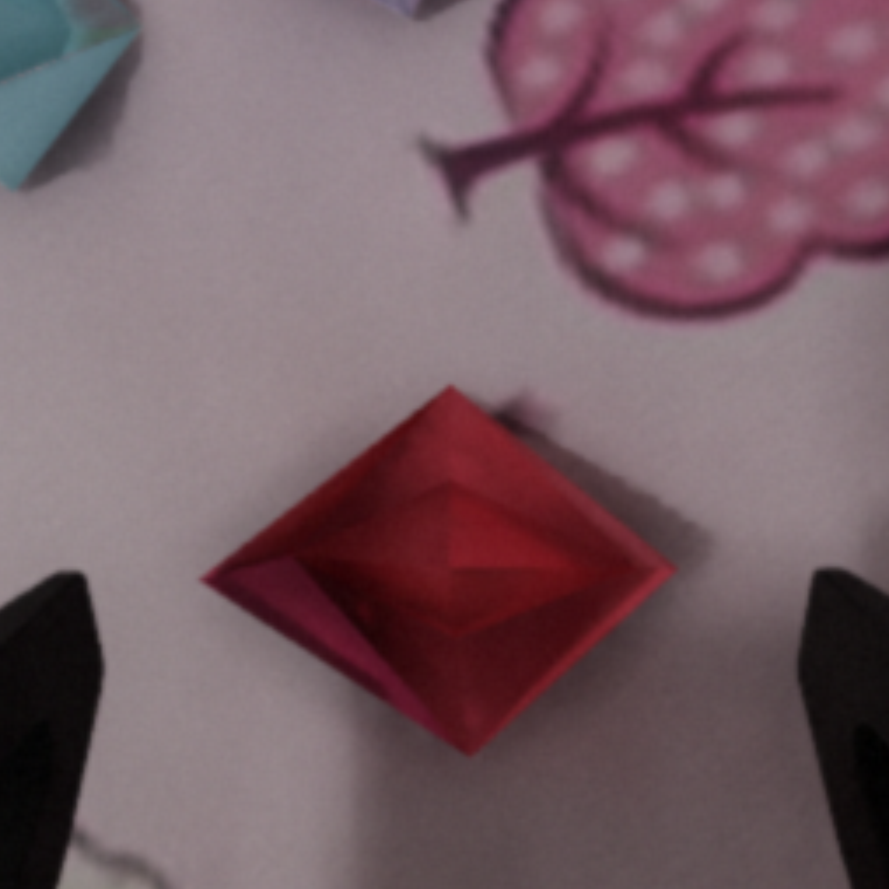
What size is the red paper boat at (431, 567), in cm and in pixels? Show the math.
Physical span ≈ 4.3 cm
Edges: (325, 481), (563, 674)
Span in the image = √((563 - 325)² + (674 - 481)²) = 306 px
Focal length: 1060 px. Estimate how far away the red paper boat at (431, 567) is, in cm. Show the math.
Depth = focal length × physical span / span in the image = 1060 × 4.3 / 306 = 14.9 cm
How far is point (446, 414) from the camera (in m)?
0.164
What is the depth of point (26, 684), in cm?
9.4
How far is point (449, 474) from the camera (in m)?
0.162
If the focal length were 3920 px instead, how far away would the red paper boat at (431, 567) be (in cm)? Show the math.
Depth = focal length × physical span / span in the image = 3920 × 4.3 / 306 = 55.1 cm
